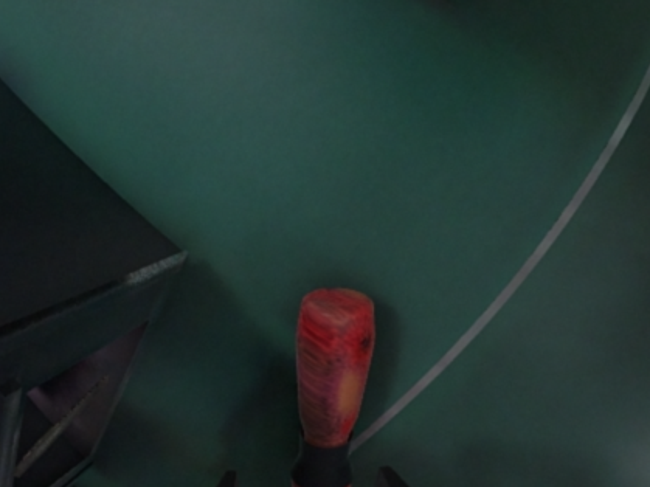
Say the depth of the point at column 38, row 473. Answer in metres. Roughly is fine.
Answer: 0.19 m
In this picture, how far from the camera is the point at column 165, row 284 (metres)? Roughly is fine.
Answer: 0.17 m
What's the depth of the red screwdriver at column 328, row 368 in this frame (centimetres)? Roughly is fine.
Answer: 15 cm
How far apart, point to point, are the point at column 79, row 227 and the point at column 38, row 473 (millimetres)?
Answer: 181 mm
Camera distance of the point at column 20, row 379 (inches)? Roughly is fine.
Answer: 4 in
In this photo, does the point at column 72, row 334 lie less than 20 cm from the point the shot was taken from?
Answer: yes
